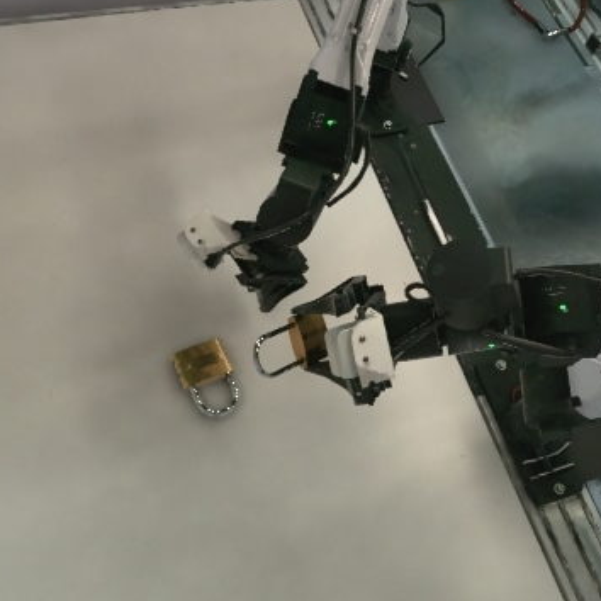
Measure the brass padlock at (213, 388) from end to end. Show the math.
Actual size ≈ 9.9 cm
Opposite edges: (195, 344), (224, 414)
Size in the image = √((224 − 195)² + (414 − 344)²) = 76 px
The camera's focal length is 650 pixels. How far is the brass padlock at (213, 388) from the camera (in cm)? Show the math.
Distance from the camera = focal length × actual size / size in the image = 650 × 9.9 / 76 = 84.7 cm
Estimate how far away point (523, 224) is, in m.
1.019
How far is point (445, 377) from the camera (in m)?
0.885
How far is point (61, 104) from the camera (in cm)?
100.4
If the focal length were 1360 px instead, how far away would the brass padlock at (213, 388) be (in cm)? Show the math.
Distance from the camera = focal length × actual size / size in the image = 1360 × 9.9 / 76 = 177.2 cm
